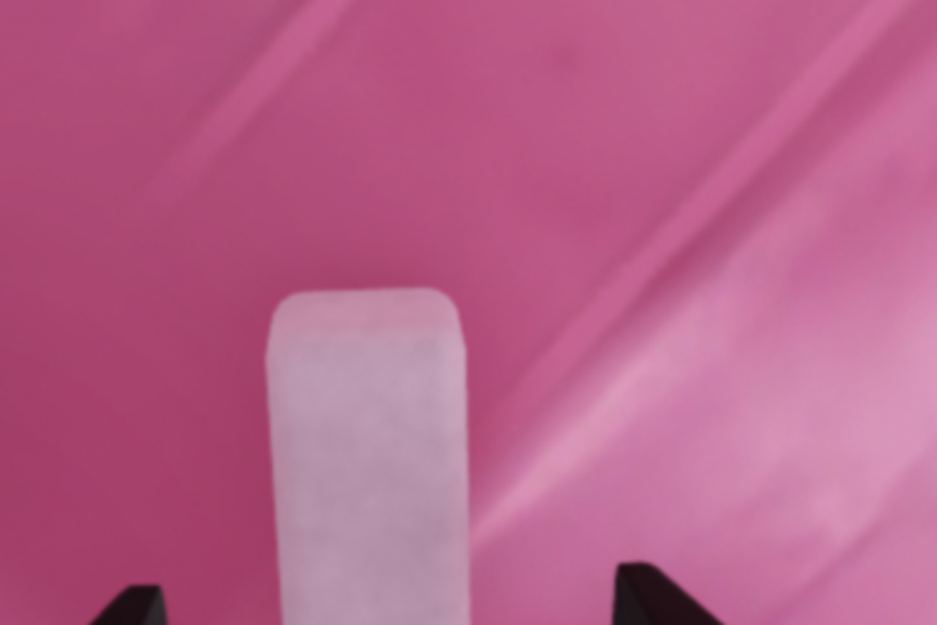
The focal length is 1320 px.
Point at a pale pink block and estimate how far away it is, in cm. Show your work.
Pixel: (405, 536)
Edges: (277, 554), (467, 549)
Span in pixels = sqrt((467 - 277)**2 + (554 - 549)**2) = 190 px
Physical span ~ 1.7 cm
Distance from the camera = focal length * physical span / span in pixels = 1320 * 1.7 / 190 = 11.8 cm
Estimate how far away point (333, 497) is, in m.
0.11
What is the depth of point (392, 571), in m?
0.12
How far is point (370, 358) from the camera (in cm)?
10.9
